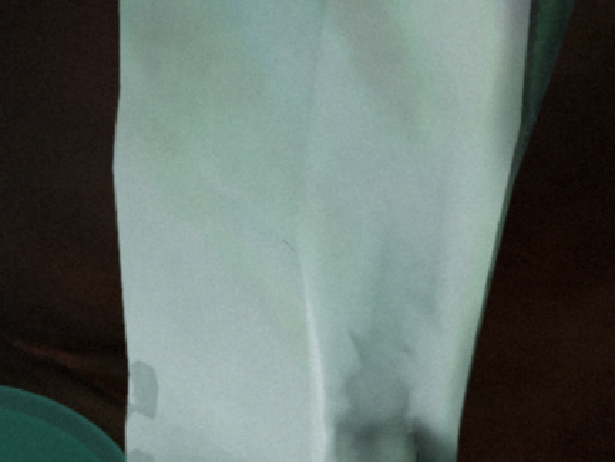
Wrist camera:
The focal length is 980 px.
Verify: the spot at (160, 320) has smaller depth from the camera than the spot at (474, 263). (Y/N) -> N
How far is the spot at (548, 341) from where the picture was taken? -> 19.8 centimeters
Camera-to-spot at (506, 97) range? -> 7.2 centimeters
